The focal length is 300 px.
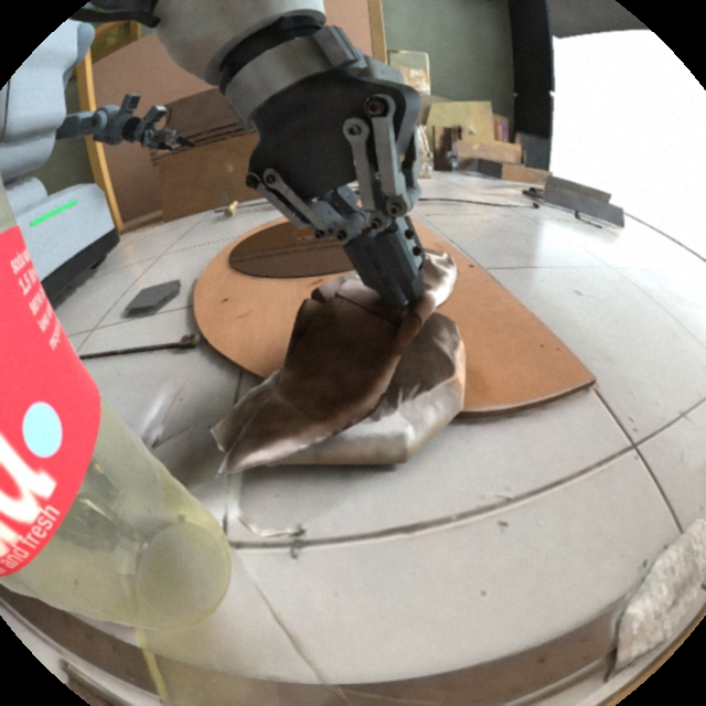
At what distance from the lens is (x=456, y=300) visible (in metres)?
0.316

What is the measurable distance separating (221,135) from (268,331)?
1.198 m

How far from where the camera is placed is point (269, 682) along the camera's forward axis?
8.1 centimetres

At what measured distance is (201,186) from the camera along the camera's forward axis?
3.052 feet

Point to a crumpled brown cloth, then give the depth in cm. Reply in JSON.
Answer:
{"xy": [388, 355], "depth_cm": 16.0}

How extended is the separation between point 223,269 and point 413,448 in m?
0.404

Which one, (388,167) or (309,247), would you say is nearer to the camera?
(388,167)

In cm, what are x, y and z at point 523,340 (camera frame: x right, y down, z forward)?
(16.2, -1.2, 25.6)

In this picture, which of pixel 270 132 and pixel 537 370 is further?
pixel 537 370

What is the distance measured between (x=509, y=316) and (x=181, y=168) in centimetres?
122.4

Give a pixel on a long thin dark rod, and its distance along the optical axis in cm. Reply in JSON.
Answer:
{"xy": [188, 341], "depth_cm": 29.1}

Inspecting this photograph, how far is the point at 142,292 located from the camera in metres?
0.411

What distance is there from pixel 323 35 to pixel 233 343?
26.3cm

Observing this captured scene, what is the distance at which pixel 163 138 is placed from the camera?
1.677 feet

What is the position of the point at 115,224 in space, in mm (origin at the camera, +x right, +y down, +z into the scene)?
(-1066, -577, 978)

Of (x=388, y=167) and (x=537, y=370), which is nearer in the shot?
(x=388, y=167)

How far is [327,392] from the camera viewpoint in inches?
6.34

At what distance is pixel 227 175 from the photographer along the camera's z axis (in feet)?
3.063

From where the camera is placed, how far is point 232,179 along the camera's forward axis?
0.941 meters
